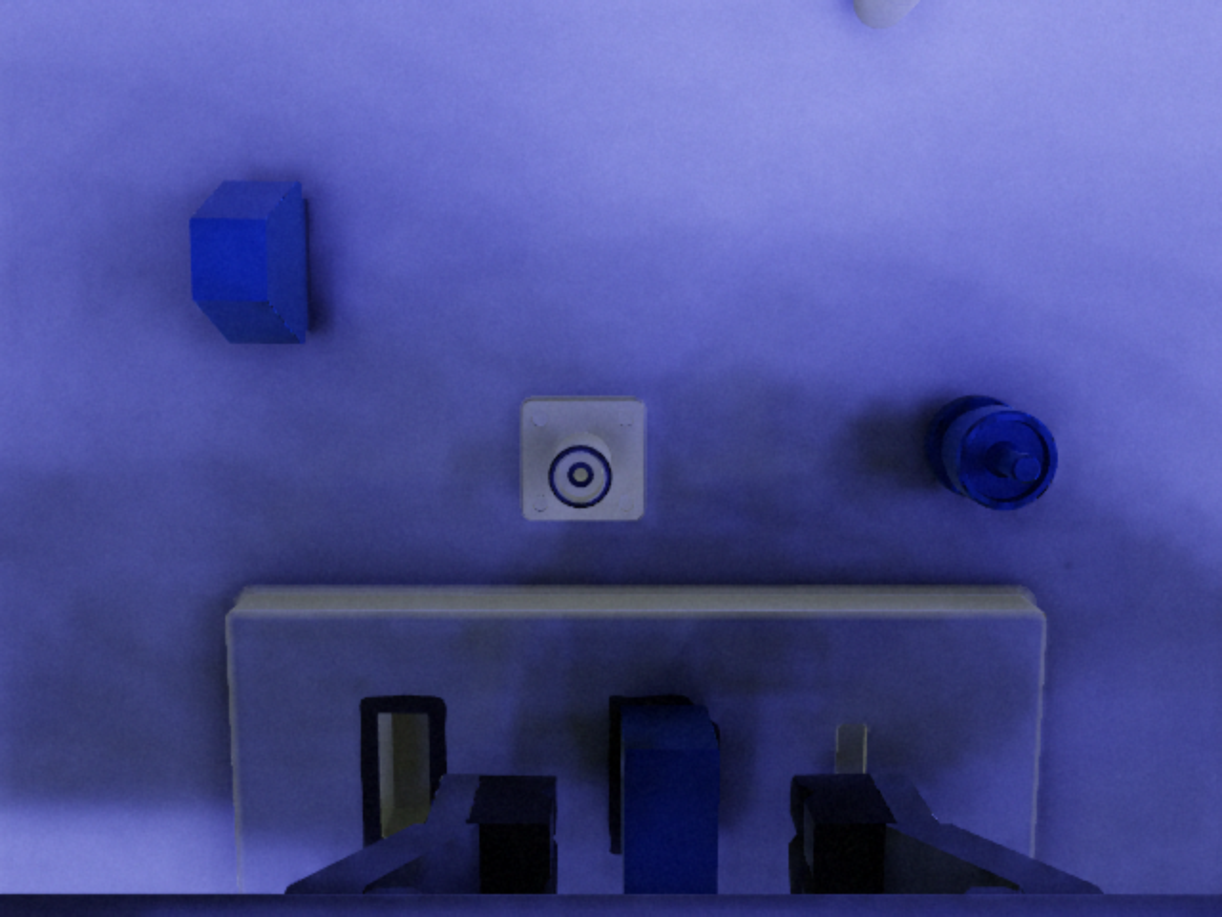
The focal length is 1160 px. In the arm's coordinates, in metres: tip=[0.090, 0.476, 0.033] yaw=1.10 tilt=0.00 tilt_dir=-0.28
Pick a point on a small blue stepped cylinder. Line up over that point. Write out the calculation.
Small blue stepped cylinder: pixel (978, 465)
Spot straight below the gripper: (664, 750)
Offset right in the image ≈ 0.041 m
Offset up in the image ≈ 0.047 m
Image right, in the arm's axes = (cos(yaw), sin(yaw)) = (cos(1.10), sin(1.10)) = (0.454, 0.891)
Image up, in the arm's axes = (-sin(yaw), cos(yaw)) = (-0.891, 0.454)
Move = offset right × image right + offset up × image up = 0.041 × (0.454, 0.891) + 0.047 × (-0.891, 0.454) = (-0.023, 0.058) m
Goal = tip + move = (0.090, 0.476) + (-0.023, 0.058) = (0.067, 0.534) m
Length of the move = √((-0.023)² + 0.058²) = 0.062 m
Lined up to begin with (within 0.02 m)? 0.062 ≥ 0.02, so no
